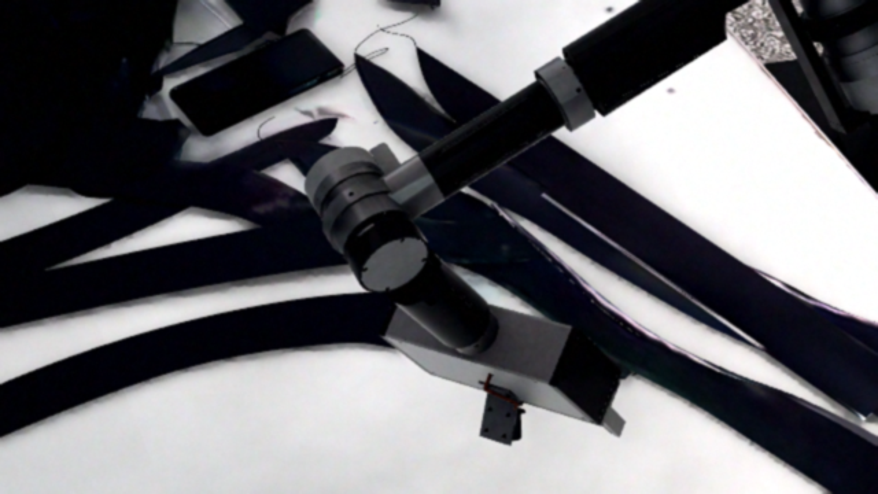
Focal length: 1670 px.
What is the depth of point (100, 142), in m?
1.65
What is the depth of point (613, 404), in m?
1.43
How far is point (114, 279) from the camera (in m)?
1.55
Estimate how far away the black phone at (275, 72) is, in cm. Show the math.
Physical size ≈ 16.9 cm
Opposite edges: (185, 115), (327, 48)
Size in pixels = √((327 - 185)² + (115 - 48)²) = 157 px
Distance = focal length × physical size / size in pixels = 1670 × 16.9 / 157 = 179.8 cm
